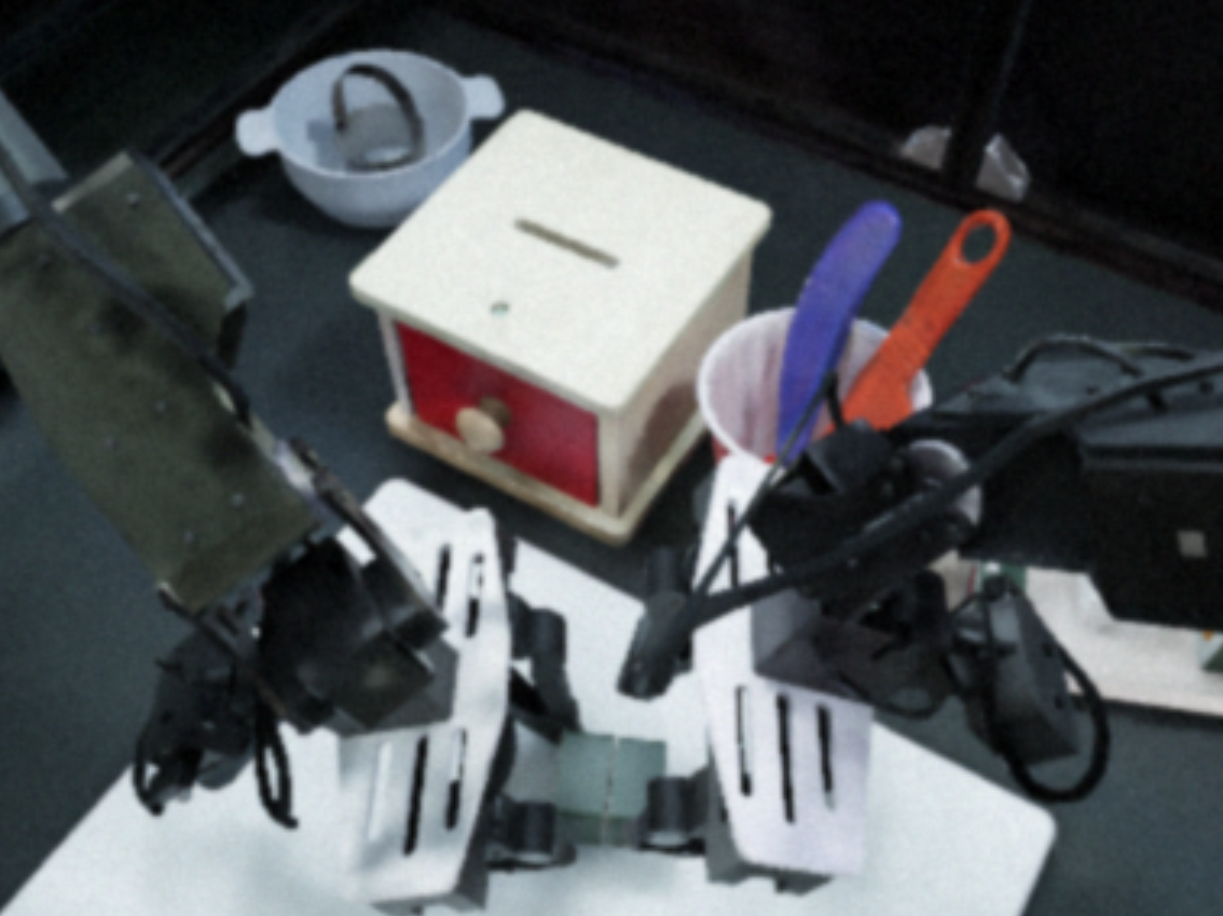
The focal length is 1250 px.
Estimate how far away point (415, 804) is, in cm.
43.3
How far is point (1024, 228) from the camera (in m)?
0.751
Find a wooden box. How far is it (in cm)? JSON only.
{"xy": [587, 296], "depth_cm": 57.1}
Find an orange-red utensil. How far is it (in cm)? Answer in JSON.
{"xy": [914, 335], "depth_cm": 53.6}
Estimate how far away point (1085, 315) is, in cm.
71.8
